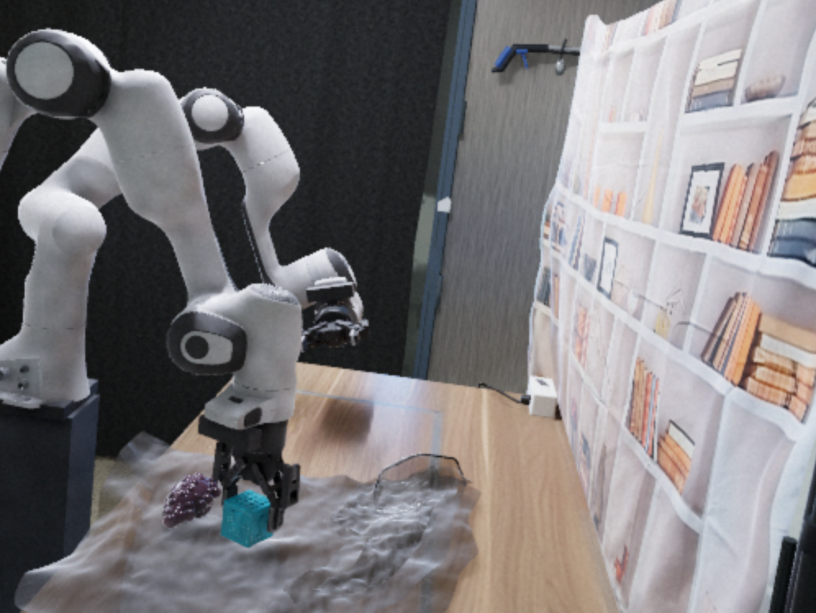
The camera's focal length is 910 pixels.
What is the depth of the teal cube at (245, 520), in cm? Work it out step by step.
Real size ~ 8.1 cm
Edge pixels: (242, 491), (248, 547)
Size in the image = sqrt((248 - 242)**2 + (547 - 491)**2) = 56 px
Distance = focal length * real size / size in the image = 910 * 8.1 / 56 = 131.6 cm
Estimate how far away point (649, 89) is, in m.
1.476
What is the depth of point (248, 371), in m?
1.224
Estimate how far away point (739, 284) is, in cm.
100.9
